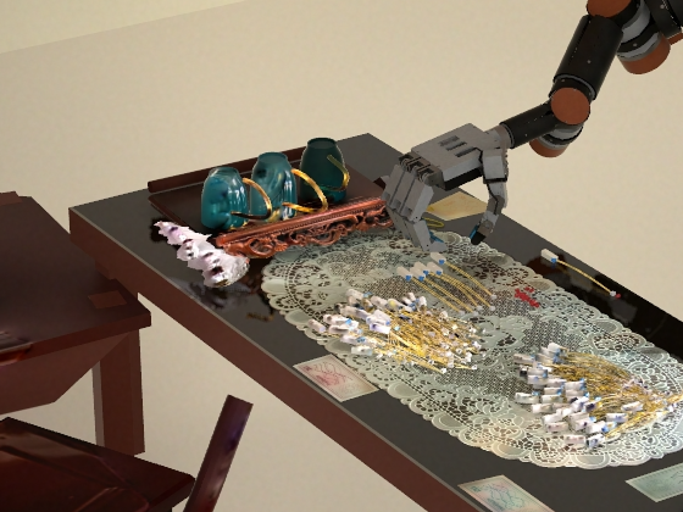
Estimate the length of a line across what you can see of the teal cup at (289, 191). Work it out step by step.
Actual span ≈ 10.2 cm
Edges: (277, 152), (296, 213)
Span in pixels = √((296 − 277)² + (213 − 152)²) = 64 px
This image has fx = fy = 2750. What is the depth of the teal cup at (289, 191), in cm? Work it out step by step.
Depth = focal length × actual span ÷ span in pixels = 2750 × 10.2 ÷ 64 = 438.3 cm
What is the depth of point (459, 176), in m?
4.25
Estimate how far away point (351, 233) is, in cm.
437.1
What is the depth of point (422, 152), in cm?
428.3
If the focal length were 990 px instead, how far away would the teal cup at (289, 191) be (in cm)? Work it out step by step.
Depth = focal length × actual span ÷ span in pixels = 990 × 10.2 ÷ 64 = 157.8 cm
